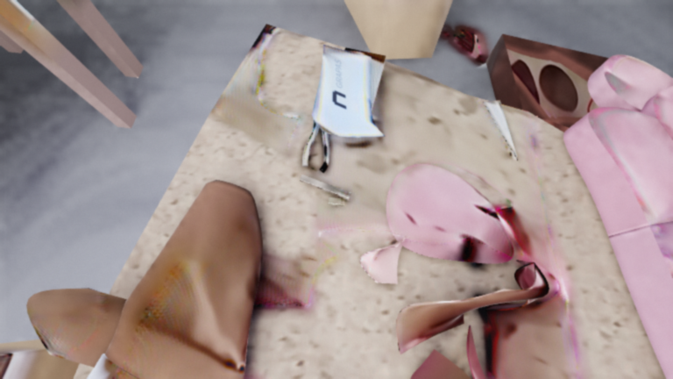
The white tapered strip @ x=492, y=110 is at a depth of 680 mm.
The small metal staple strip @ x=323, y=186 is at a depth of 612 mm.
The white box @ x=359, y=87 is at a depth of 658 mm.
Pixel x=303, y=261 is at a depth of 570 mm.
